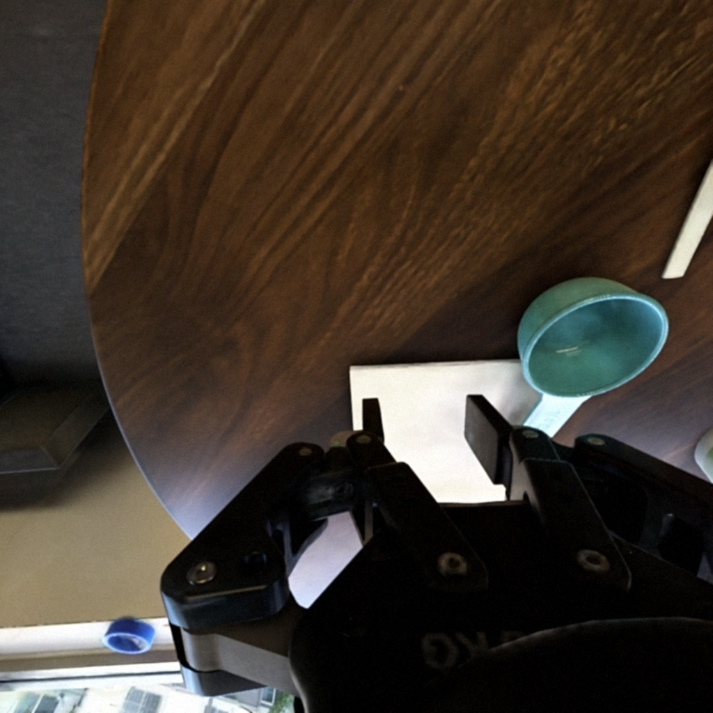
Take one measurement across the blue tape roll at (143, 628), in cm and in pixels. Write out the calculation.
True size ≈ 9.4 cm
Edge pixels: (107, 628), (151, 643)
Size in the image = √((151 - 107)² + (643 - 628)²) = 46 px
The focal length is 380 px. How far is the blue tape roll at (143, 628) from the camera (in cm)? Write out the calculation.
Depth = focal length × true size / size in the image = 380 × 9.4 / 46 = 77.7 cm
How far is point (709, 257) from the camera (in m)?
0.185
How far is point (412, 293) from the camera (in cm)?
19.5
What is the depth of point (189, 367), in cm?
21.9
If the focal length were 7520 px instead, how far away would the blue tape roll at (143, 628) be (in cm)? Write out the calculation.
Depth = focal length × true size / size in the image = 7520 × 9.4 / 46 = 1536.7 cm
